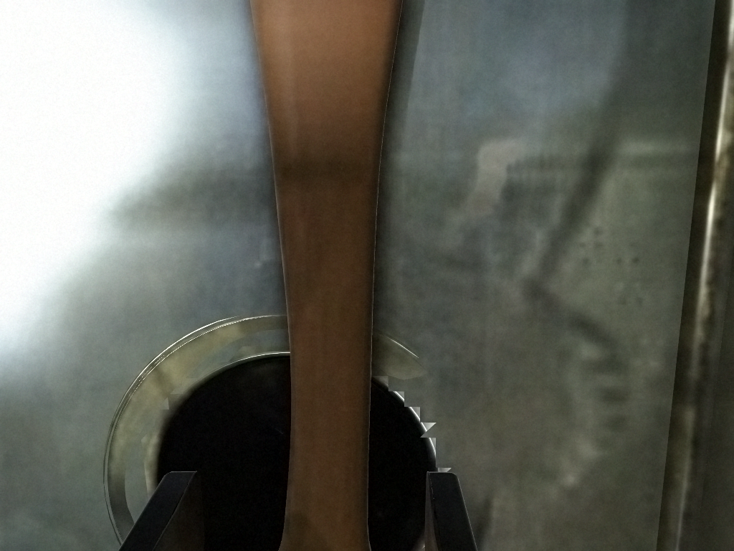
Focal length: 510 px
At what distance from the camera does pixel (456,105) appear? Approx. 132 millimetres.
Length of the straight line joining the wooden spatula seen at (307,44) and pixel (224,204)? Approx. 47 millimetres.
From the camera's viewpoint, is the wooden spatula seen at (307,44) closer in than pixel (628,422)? Yes.
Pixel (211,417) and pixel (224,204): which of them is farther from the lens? Pixel (211,417).
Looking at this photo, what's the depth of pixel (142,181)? Approx. 137 millimetres.
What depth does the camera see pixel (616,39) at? Approx. 126 millimetres.
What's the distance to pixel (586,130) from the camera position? Approx. 131 millimetres.
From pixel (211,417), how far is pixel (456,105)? Approx. 122 millimetres.
